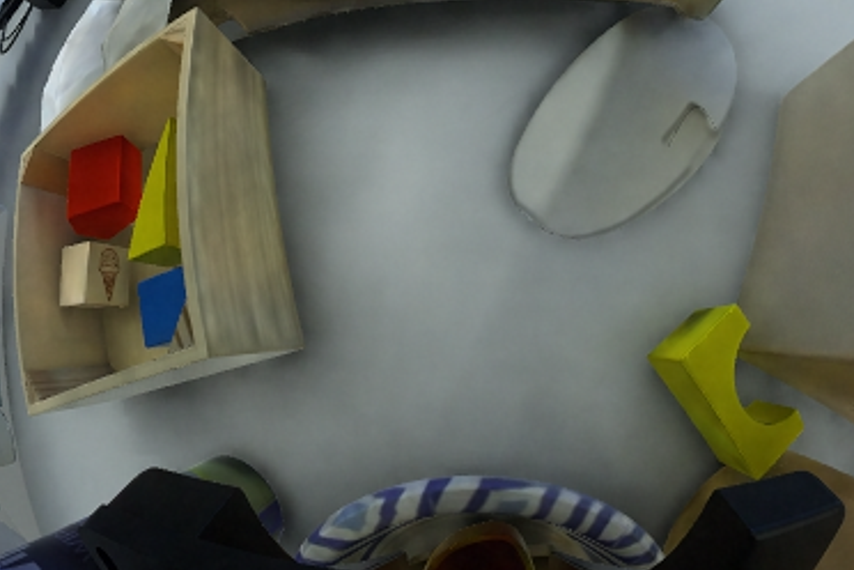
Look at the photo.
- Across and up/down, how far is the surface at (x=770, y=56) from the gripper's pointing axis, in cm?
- The sideways and vertical offset from the gripper's axis to the surface at (x=770, y=56) is 15.7 cm to the right and 22.1 cm up.
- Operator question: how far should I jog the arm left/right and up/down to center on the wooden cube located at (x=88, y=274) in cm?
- Move 17.7 cm to the left and 11.1 cm up to align with the wooden cube located at (x=88, y=274).
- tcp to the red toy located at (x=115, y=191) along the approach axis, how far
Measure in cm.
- 3.5 cm more.
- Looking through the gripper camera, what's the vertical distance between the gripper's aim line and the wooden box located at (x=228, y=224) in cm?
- Roughly 12.5 cm up.
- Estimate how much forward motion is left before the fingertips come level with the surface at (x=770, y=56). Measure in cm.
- 7.7 cm in the pointing direction.
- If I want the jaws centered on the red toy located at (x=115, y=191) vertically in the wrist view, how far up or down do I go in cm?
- A correction of 14.7 cm up.
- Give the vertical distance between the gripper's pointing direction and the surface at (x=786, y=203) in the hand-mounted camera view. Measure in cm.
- Nudge it 13.6 cm up.
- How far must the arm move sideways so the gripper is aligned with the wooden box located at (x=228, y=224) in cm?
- Roughly 8.1 cm to the left.
